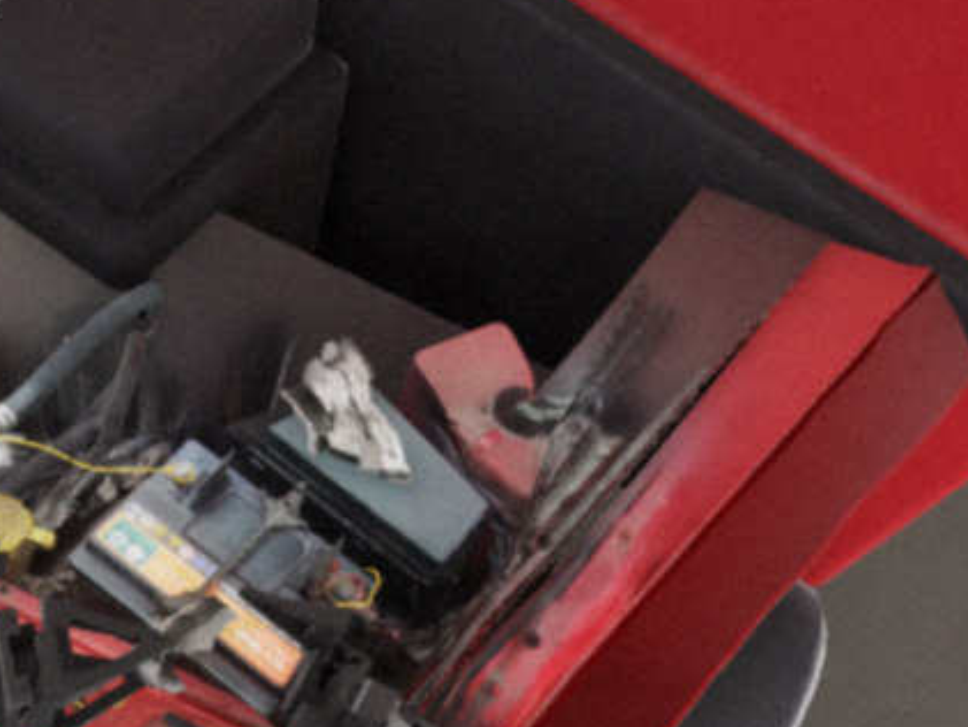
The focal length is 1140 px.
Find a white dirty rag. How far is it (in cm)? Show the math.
Pixel: (350, 419)
Edge pixels: (308, 444), (377, 409)
Apparent span = √((377 - 308)² + (444 - 409)²) = 77 px
True span ≈ 7.4 cm
Depth = focal length × true span / apparent span = 1140 × 7.4 / 77 = 109.6 cm
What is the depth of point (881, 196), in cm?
125.6
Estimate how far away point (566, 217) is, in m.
1.465
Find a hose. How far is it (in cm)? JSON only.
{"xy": [95, 330], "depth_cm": 115.7}
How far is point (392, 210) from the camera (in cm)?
164.9
